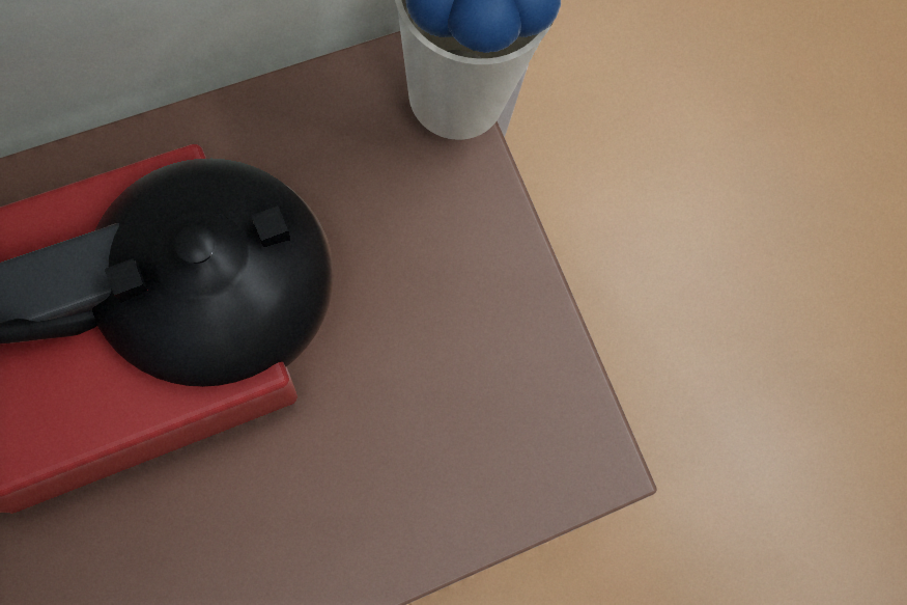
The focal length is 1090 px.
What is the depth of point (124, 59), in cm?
54.4
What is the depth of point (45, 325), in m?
0.451
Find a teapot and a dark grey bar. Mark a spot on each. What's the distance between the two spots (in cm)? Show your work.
Teapot: pixel (257, 269), depth: about 46.0 cm
Dark grey bar: pixel (35, 278), depth: about 45.2 cm
Difference across the image: about 9.0 cm
Depth difference = 46.0 - 45.2 = 0.8 cm
Total distance = sqrt(difference across the image^2 + depth difference^2) = sqrt(9.0^2 + 0.8^2) = 9.0 cm
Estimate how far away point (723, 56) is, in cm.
126.4
